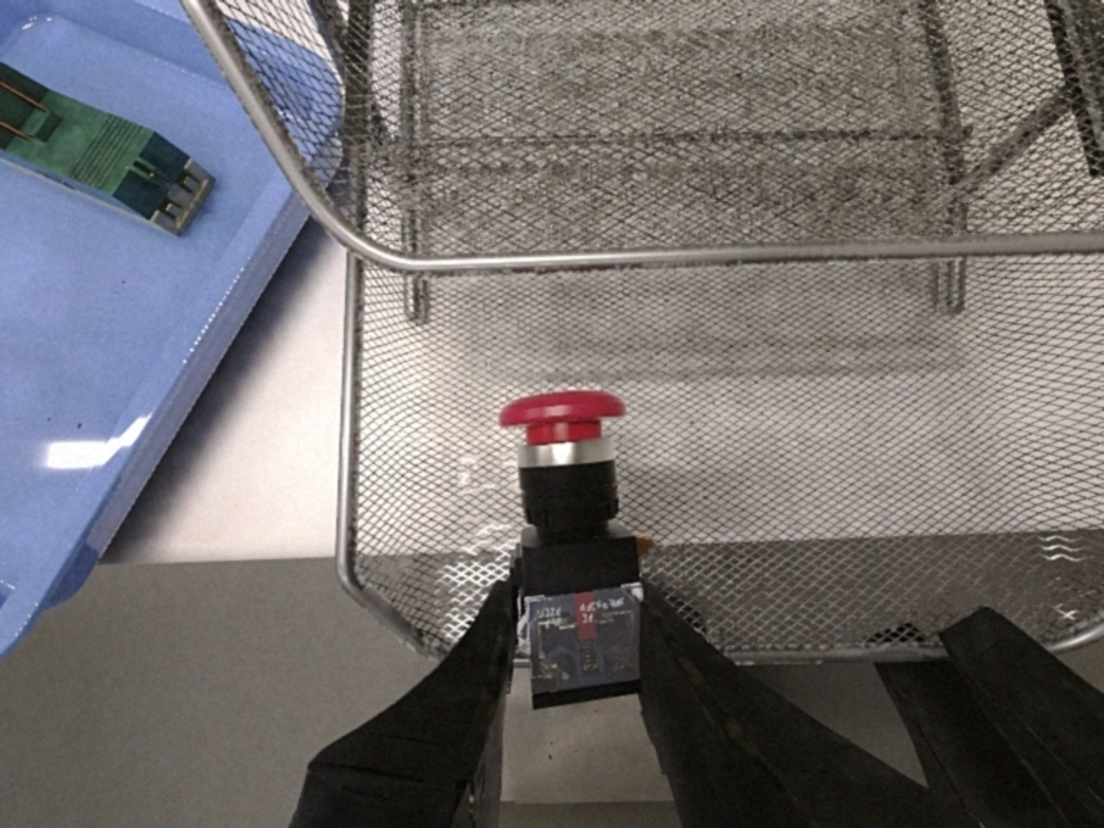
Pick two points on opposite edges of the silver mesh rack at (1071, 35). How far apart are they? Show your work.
True size ~ 27.3 cm
Edges: (343, 332), (1097, 332)
Size in pixels = 1097 - 343 = 754 px
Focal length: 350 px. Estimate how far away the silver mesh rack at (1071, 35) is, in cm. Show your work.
Distance = focal length * true size / size in pixels = 350 * 27.3 / 754 = 12.7 cm
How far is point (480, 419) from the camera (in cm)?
18.5
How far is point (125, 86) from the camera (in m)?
0.211
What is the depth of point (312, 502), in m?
0.179
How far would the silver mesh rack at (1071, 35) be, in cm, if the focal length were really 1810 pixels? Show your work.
Distance = focal length * true size / size in pixels = 1810 * 27.3 / 754 = 65.5 cm
